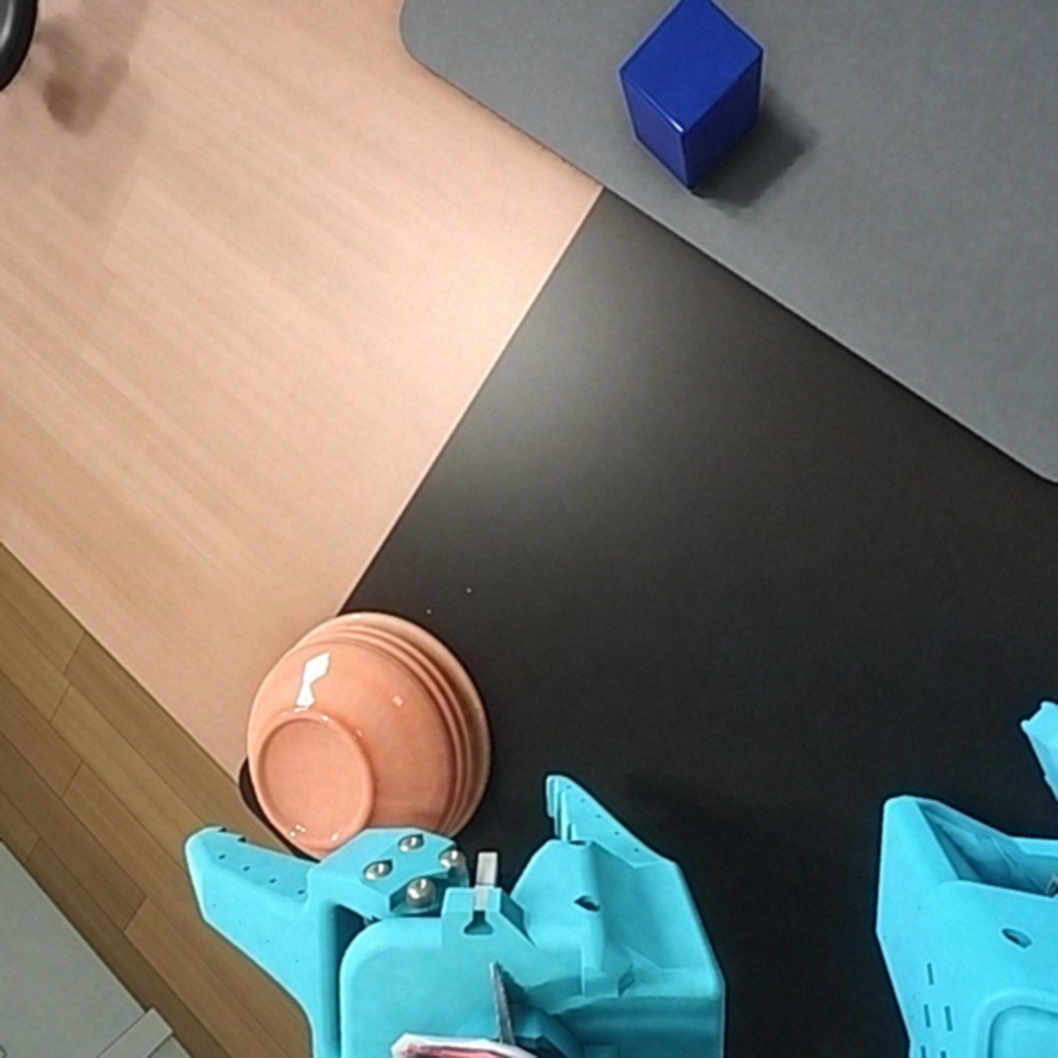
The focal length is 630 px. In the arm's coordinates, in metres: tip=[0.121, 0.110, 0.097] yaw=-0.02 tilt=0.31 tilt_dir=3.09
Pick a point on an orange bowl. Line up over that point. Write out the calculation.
Orange bowl: at (314, 755)
Going straight down, the gripper lands at: (537, 730)
Error right in the image ≈ -0.070 m
Error up in the image ≈ -0.001 m
Image right, in the arm's axes = (cos(yaw), sin(yaw)) = (cos(-0.02), sin(-0.02)) = (1.000, -0.020)
Image up, in the arm's axes = (-sin(yaw), cos(yaw)) = (0.020, 1.000)
Move = error right × image right + error up × image up = -0.070 × (1.000, -0.020) + (-0.001) × (0.020, 1.000) = (-0.070, 0.000) m
New position = tip + move = (0.121, 0.110) + (-0.070, 0.000) = (0.051, 0.110) m
Length of the move = √((-0.070)² + 0.000²) = 0.070 m
Lined up before moving (within 0.02 m)? 0.070 ≥ 0.02, so no
